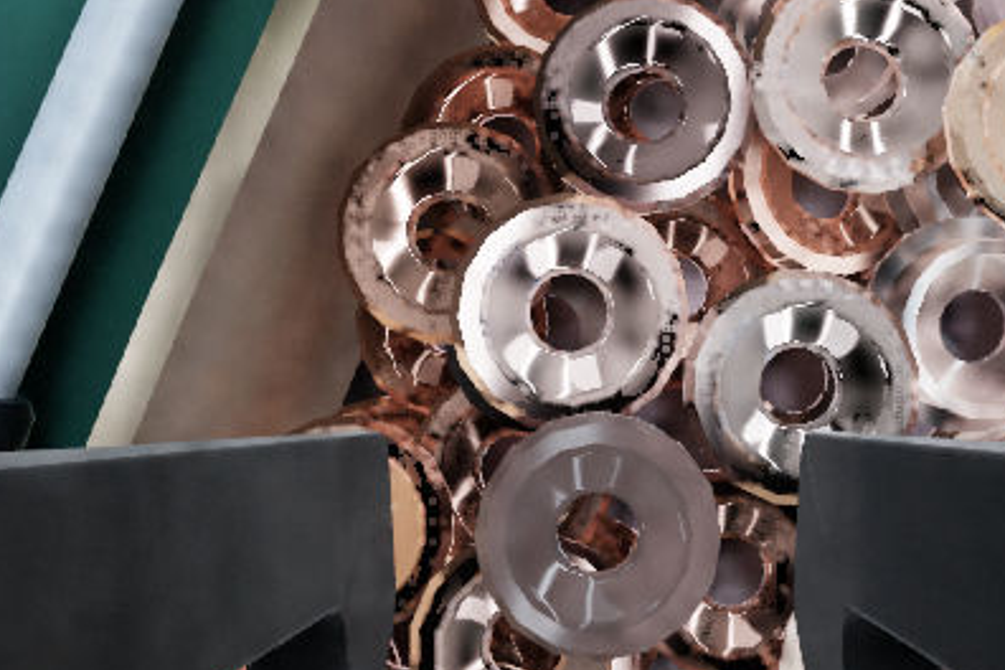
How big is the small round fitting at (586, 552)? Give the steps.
True size ≈ 2.1 cm
Edges: (532, 639), (664, 431)
Size in pixels = √((664 - 532)² + (639 - 431)²) = 246 px
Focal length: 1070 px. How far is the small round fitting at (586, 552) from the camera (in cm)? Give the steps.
Depth = focal length · true size / size in pixels = 1070 · 2.1 / 246 = 9.1 cm
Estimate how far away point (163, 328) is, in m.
0.083
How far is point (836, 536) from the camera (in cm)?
6.4
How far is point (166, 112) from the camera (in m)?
0.159
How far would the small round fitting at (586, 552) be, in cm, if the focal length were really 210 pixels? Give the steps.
Depth = focal length · true size / size in pixels = 210 · 2.1 / 246 = 1.8 cm
